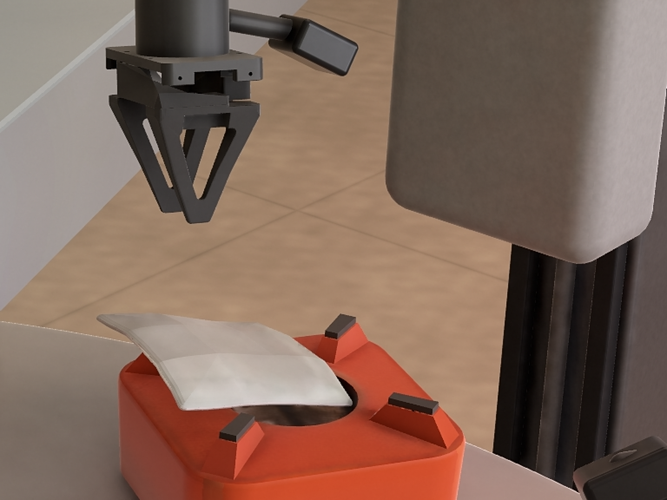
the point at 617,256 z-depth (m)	1.78
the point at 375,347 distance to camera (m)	1.64
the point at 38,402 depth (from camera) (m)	1.70
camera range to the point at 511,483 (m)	1.63
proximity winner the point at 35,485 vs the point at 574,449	point at 35,485
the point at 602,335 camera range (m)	1.81
